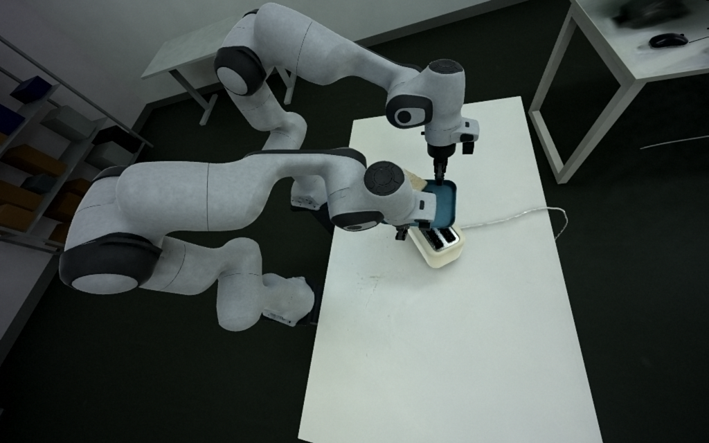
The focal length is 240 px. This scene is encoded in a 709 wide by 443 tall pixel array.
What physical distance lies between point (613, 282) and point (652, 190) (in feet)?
2.187

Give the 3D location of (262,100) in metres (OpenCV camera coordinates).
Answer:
(-0.261, -0.341, 0.690)

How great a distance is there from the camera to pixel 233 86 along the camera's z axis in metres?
0.551

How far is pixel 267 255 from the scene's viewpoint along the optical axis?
2080 millimetres

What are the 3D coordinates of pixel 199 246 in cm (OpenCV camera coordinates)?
(-35.5, 5.8, 55.9)

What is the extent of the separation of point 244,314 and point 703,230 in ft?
7.571

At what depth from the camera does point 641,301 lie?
1.281m

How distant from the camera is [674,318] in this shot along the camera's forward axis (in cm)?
121.8

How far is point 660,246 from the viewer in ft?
4.458

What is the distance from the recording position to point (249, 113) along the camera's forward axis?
0.709m

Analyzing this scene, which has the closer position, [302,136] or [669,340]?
[302,136]

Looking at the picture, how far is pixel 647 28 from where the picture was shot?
1.105 meters

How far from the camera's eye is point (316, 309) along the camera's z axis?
3.170 ft

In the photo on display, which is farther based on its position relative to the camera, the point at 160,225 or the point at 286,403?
the point at 286,403

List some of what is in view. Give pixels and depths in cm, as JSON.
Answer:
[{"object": "mouse", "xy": [661, 39], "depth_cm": 102.1}]

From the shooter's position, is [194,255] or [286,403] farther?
[286,403]

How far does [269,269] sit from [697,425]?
242.5 centimetres

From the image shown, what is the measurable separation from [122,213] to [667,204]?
2.425 metres
